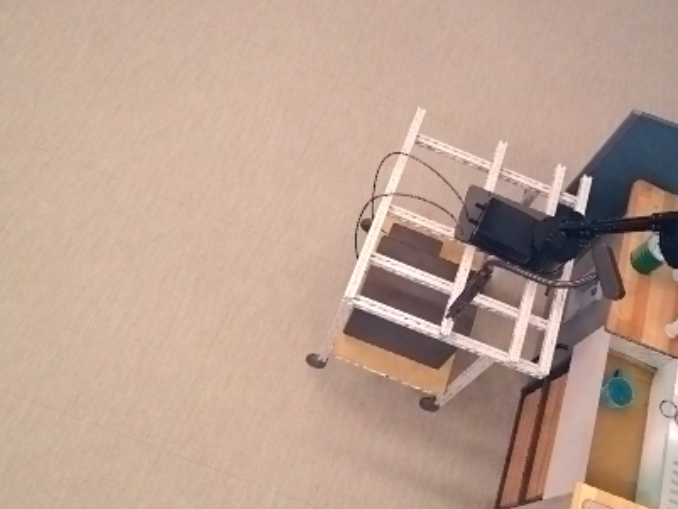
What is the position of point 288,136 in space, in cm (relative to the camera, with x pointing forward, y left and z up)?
(214.1, 14.7, 35.0)

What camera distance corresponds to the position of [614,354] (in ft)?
4.972

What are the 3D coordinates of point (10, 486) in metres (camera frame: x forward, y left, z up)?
(1.669, 0.712, -0.505)

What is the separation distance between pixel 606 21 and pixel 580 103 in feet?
1.392

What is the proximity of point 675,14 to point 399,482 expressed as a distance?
204.0 centimetres

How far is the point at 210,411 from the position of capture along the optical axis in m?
1.788

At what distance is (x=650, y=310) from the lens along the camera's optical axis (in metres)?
1.467

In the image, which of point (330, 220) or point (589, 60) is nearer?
point (330, 220)

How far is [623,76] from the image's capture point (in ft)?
8.012

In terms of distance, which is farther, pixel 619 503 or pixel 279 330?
pixel 279 330

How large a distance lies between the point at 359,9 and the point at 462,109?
0.492 metres

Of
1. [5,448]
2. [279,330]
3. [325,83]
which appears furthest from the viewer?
[325,83]

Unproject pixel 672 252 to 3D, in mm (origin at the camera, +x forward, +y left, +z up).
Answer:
(1113, -535, 2)

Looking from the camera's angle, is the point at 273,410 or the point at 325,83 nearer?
the point at 273,410

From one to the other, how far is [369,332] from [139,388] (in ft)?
1.893

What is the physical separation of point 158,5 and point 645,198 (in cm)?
156.4

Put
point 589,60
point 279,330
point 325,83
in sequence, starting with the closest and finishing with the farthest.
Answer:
point 279,330
point 325,83
point 589,60

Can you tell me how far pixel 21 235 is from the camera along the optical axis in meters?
1.905

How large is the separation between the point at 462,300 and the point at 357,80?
1159mm

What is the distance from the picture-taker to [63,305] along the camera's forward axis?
1.847 meters

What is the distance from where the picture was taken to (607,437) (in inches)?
56.90

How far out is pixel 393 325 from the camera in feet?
5.173

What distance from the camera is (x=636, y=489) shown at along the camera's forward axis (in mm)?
1409
